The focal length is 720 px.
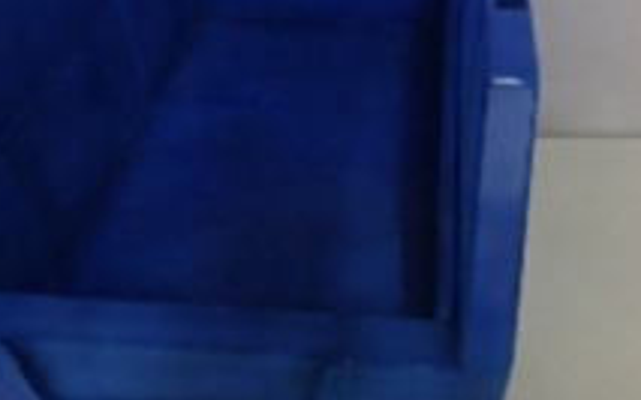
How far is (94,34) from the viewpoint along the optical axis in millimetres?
260

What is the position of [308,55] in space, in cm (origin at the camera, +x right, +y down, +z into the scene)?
(-0.4, -6.8, 33.6)

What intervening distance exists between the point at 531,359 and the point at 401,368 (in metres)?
0.35

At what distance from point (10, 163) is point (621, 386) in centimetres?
39.6

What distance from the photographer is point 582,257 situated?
1.755 feet

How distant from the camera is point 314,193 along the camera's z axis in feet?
0.89

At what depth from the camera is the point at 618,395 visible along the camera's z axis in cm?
45.3

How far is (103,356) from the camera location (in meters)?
0.17

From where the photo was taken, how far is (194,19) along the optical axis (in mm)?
357

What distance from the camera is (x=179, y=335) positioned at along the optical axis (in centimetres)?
16.6

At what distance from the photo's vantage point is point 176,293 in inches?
9.58

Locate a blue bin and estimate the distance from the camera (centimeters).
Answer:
[170,58], 33.0 centimeters

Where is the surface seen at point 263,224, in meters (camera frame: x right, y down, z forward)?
(-0.019, 0.008, 0.263)

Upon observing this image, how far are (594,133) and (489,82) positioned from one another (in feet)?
1.79
